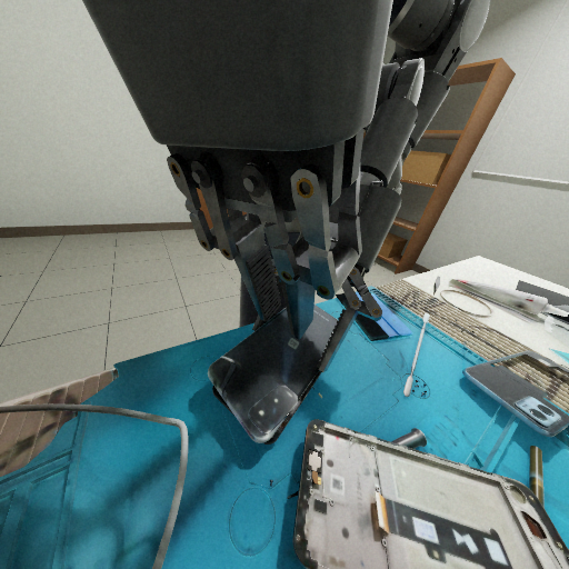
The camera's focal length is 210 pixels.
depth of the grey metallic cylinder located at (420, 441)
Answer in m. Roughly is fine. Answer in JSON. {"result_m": 0.17}
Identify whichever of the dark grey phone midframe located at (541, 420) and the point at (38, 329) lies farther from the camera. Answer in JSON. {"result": "point at (38, 329)"}
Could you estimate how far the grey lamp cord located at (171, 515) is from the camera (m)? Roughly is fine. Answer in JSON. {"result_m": 0.09}
